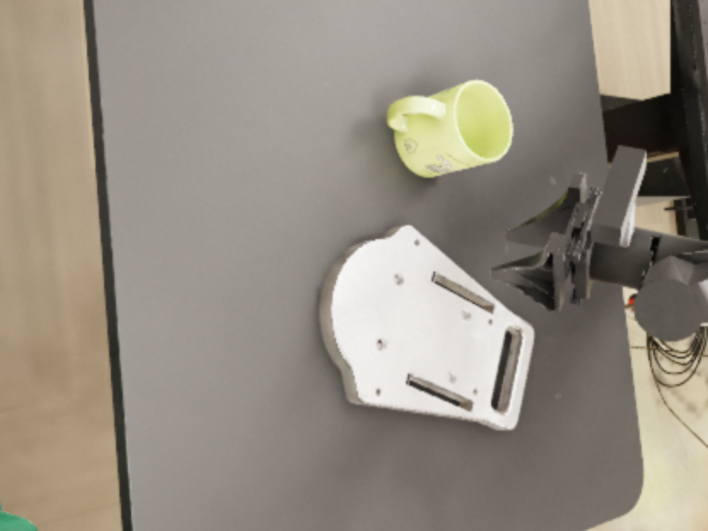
<question>When you look at this picture and think about how far things are from the camera, which would you say is nearer, the surface at (534,376) or the yellow-green mug at (441,125)?</question>
<answer>I'd say the yellow-green mug at (441,125).</answer>
<question>When you look at this picture and think about how far things are from the camera, which would you say is nearer, the silver metal plate at (383,277) or the surface at (678,398)?</question>
<answer>I'd say the silver metal plate at (383,277).</answer>
<question>When you look at this picture and think about how far things are from the camera, which would you say is nearer, the surface at (644,142) or the surface at (638,55)?</question>
<answer>I'd say the surface at (644,142).</answer>
<question>When you look at this picture and think about how far things are from the camera, which would you say is nearer, the surface at (19,412) or the surface at (292,477)?</question>
<answer>I'd say the surface at (292,477).</answer>
<question>Is the surface at (246,311) less than 1 m out from the lens? (yes/no)</question>
<answer>yes</answer>
